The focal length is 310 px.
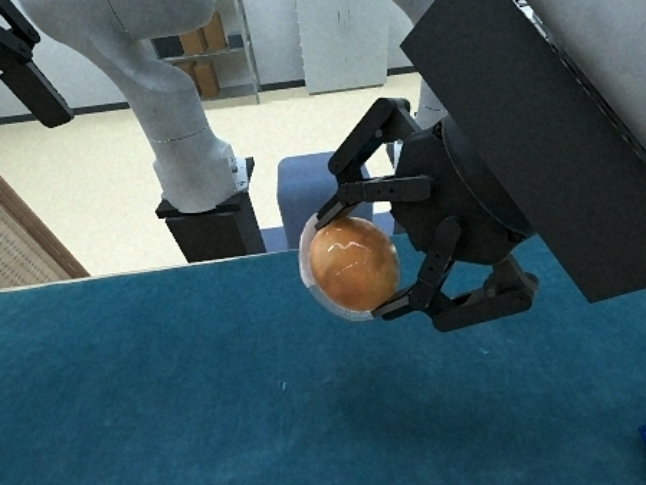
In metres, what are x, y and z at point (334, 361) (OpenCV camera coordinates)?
(0.015, 0.143, 0.363)

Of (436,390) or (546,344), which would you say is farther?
(546,344)

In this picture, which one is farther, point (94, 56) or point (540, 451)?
point (94, 56)

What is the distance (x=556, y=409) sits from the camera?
0.301m

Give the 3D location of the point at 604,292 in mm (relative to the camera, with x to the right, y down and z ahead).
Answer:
(73, 13, 77)

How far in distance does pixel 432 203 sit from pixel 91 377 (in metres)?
0.447

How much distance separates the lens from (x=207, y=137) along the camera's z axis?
0.574 m

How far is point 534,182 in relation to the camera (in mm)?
80

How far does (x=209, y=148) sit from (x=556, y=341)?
610mm

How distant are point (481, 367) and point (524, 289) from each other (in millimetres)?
233

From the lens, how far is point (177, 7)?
0.429m

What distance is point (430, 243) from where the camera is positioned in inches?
6.96

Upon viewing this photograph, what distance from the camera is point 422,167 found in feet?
0.545

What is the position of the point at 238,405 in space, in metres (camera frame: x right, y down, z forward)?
(-0.093, 0.180, 0.338)

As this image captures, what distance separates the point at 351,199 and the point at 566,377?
0.322 metres

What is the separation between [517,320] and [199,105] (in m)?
0.594

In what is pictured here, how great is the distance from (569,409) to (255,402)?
1.064ft

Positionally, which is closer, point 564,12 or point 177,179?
point 564,12

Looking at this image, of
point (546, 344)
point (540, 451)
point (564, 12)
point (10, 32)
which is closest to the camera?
point (564, 12)

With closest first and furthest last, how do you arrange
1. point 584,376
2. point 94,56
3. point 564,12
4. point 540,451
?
point 564,12, point 540,451, point 584,376, point 94,56

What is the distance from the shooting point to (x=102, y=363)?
39.5 centimetres

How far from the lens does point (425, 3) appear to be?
430 mm

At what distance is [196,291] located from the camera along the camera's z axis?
0.472 metres
